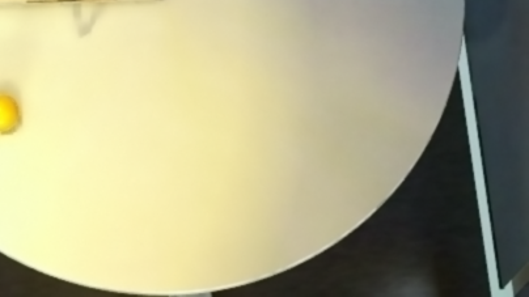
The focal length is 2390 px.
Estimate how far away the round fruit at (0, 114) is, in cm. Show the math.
Physical size ≈ 5.9 cm
Edge pixels: (0, 94), (0, 131)
Size in pixels = 131 - 94 = 37 px
Distance = focal length · physical size / size in pixels = 2390 · 5.9 / 37 = 381.1 cm
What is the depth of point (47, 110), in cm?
382.2
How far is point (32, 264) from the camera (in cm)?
374.4
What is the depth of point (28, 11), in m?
3.87
